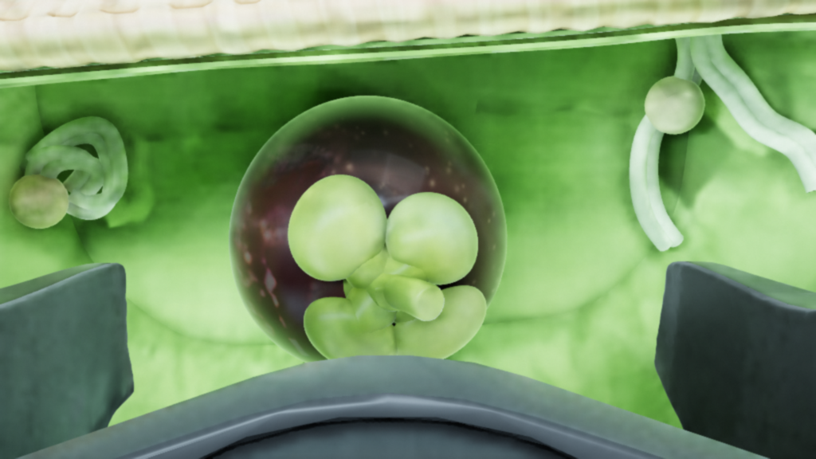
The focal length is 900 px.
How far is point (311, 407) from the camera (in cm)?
6.2
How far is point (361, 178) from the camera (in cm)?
18.2
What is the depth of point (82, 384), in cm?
13.5
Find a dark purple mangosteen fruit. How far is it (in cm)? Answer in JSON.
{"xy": [344, 178], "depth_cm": 17.3}
